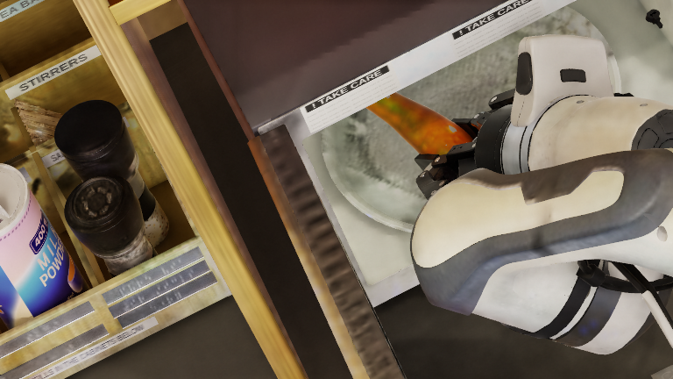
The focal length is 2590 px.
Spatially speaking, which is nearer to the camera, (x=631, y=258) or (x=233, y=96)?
(x=631, y=258)

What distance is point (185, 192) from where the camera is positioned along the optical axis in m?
1.817

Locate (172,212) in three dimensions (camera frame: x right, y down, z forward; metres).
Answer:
(-0.142, 0.020, 2.234)

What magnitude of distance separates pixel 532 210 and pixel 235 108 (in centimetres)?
48.6

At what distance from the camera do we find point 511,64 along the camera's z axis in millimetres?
2163

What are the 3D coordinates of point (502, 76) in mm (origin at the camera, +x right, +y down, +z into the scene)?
(138, -94, 2157)

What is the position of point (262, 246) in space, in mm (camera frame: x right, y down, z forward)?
(-63, 48, 2196)

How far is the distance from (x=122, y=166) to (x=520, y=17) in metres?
0.387

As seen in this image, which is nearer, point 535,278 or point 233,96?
point 535,278

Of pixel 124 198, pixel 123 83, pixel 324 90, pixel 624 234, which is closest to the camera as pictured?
pixel 624 234

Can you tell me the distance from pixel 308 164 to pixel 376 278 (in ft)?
0.545

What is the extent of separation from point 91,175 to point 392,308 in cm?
27.0

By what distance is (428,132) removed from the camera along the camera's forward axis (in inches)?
80.50

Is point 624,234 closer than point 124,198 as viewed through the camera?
Yes

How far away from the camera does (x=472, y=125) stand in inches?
80.27

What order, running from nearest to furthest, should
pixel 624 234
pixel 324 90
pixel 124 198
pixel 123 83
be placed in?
pixel 624 234 → pixel 123 83 → pixel 324 90 → pixel 124 198

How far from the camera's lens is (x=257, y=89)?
6.322ft

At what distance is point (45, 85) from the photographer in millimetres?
2214

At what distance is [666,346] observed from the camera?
6.647 feet

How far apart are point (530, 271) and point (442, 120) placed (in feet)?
1.111

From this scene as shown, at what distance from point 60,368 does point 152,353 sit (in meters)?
0.078

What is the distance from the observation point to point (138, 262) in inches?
83.31

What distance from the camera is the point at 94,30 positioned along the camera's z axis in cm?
167.8
